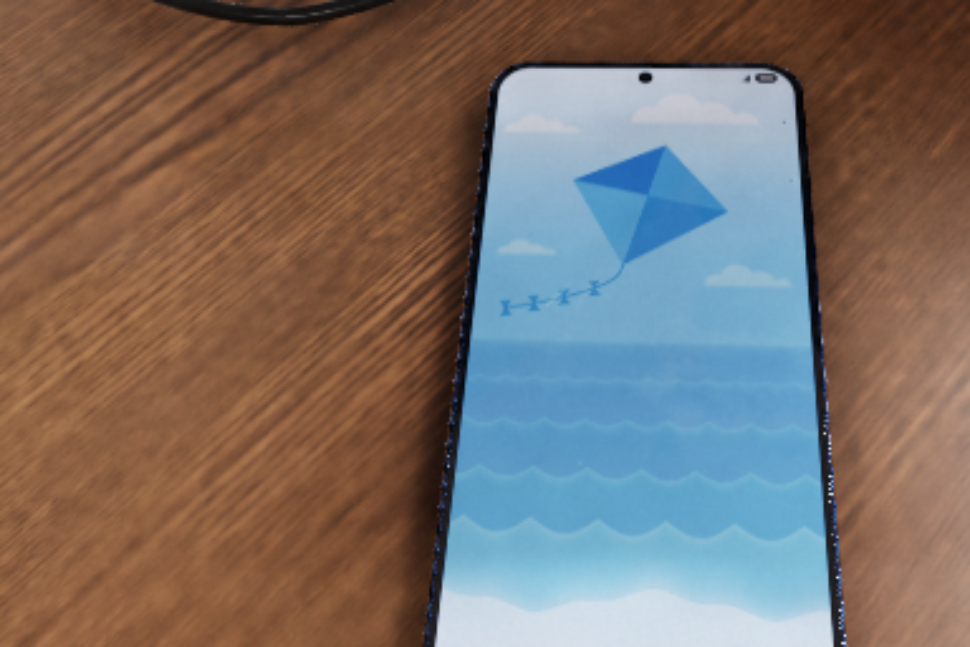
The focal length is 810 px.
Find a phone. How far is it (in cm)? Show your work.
Location: (658, 516)
Edge pixels: (450, 417), (831, 437)
Span in pixels = √((831 - 450)² + (437 - 417)²) = 382 px
True span ≈ 7.5 cm
Depth = focal length · true span / span in pixels = 810 · 7.5 / 382 = 15.9 cm
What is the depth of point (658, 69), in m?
0.196
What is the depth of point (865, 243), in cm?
18.7
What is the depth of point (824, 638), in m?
0.143
